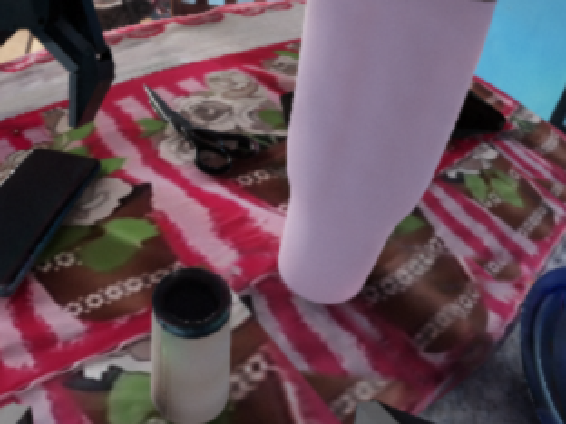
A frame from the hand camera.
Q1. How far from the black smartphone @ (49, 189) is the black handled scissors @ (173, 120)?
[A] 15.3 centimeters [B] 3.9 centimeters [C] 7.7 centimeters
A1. A

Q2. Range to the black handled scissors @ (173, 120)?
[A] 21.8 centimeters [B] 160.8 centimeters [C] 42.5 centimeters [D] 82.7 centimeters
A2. C

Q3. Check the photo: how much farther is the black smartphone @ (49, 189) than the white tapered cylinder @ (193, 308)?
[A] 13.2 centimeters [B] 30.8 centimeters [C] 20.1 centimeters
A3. A

